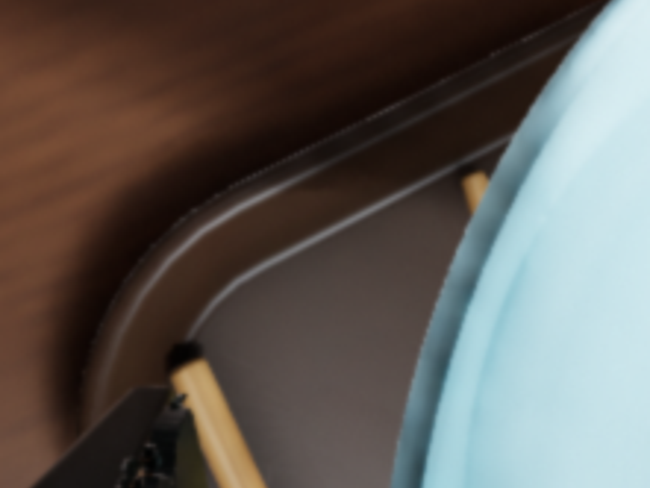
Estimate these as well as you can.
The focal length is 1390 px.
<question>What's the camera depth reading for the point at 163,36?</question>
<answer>Approximately 0.271 meters</answer>
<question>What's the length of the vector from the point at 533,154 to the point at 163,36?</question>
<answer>Approximately 0.196 meters</answer>
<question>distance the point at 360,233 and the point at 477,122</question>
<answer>Approximately 0.031 meters</answer>
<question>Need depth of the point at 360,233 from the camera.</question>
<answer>Approximately 0.268 meters</answer>
